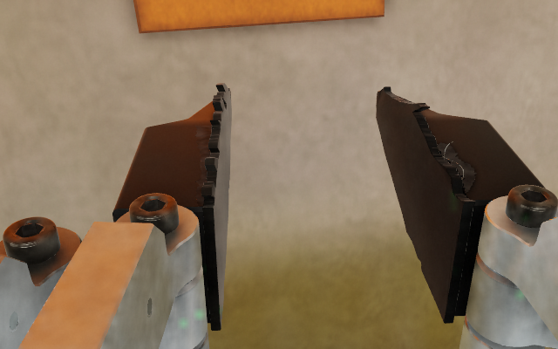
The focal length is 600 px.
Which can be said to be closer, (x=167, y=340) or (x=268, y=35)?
(x=167, y=340)

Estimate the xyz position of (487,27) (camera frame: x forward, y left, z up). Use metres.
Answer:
(0.309, -0.107, 0.076)

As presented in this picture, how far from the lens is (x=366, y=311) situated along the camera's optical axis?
352 mm

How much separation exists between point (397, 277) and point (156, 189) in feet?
0.948

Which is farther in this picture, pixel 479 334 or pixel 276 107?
pixel 276 107

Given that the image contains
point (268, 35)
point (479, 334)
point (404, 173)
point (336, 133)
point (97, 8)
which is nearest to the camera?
point (479, 334)

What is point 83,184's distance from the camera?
0.276 meters

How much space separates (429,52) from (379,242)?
10.7cm

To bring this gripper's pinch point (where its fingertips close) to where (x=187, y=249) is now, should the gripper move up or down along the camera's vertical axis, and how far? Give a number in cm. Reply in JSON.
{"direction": "down", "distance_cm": 2.6}

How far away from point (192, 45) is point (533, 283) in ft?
0.737

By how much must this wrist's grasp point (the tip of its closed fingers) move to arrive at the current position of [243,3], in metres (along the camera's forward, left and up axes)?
(0.131, 0.021, 0.057)

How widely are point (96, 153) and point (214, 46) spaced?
0.072 m

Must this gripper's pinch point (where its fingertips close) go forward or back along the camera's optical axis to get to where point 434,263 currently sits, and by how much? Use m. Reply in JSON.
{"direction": "back", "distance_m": 0.044}

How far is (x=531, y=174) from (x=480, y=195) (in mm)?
10

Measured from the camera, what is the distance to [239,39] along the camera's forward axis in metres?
0.274

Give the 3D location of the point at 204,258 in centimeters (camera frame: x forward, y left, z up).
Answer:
(7.9, 1.0, -1.1)

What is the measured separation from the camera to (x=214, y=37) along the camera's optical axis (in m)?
0.270

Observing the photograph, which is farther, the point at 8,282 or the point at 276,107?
the point at 276,107

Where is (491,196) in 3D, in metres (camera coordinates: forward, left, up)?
(0.078, -0.027, -0.003)

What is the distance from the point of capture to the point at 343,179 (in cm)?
31.6

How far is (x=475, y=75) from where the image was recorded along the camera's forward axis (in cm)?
31.7

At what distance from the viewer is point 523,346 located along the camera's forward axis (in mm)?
76

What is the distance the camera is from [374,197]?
1.067 feet

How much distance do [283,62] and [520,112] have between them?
0.143m

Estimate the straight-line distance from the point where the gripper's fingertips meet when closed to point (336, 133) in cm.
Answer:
17.4

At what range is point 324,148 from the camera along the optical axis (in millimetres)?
306

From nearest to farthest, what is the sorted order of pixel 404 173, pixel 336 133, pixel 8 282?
pixel 8 282, pixel 404 173, pixel 336 133
